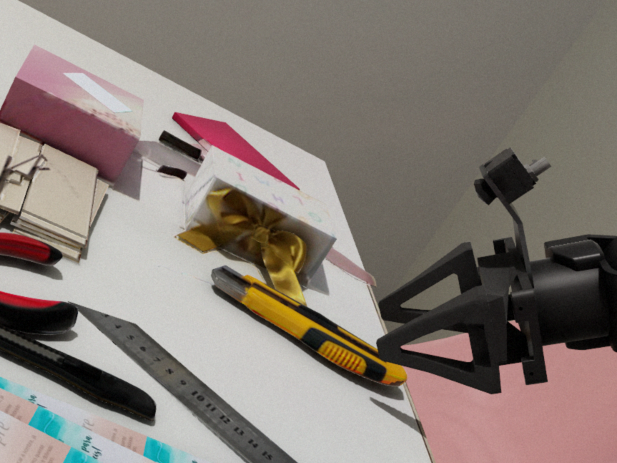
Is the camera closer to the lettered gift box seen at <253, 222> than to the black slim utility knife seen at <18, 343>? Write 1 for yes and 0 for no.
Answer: 0
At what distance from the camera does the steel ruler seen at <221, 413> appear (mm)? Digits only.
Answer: 420
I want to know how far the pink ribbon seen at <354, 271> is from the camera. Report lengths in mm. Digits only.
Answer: 699
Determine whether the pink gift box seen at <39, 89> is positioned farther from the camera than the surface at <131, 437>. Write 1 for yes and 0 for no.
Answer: 1
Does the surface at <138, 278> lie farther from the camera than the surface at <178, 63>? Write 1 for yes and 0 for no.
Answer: 0
